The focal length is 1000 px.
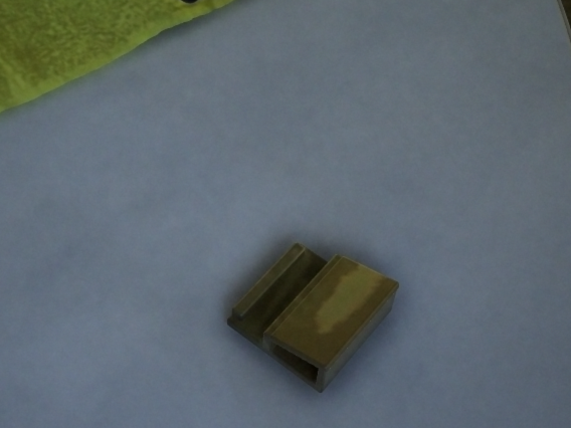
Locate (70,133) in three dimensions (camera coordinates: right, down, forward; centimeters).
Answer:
(-8.8, -3.3, 40.6)

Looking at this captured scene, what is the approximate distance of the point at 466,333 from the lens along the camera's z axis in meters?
0.363

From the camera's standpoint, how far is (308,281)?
1.199 feet

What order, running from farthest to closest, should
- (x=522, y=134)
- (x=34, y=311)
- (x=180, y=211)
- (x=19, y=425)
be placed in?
(x=522, y=134) → (x=180, y=211) → (x=34, y=311) → (x=19, y=425)

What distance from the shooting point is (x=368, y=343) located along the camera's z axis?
0.358 metres

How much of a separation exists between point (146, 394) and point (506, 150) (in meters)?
0.178

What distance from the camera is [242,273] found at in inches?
14.63

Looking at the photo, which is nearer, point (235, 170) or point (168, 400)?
point (168, 400)

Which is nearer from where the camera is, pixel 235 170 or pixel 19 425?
pixel 19 425

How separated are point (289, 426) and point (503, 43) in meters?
0.207

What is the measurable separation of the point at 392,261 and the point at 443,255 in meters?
0.020

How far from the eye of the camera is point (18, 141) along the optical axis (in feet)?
1.318

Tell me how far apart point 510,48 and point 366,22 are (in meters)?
0.063

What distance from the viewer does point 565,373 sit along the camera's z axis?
35.7 centimetres

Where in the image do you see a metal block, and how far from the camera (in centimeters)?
[325, 298], 34.8 centimeters

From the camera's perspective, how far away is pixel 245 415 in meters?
0.339

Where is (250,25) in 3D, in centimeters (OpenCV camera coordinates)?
(-1.6, -8.5, 44.8)

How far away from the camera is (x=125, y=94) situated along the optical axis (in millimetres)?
420
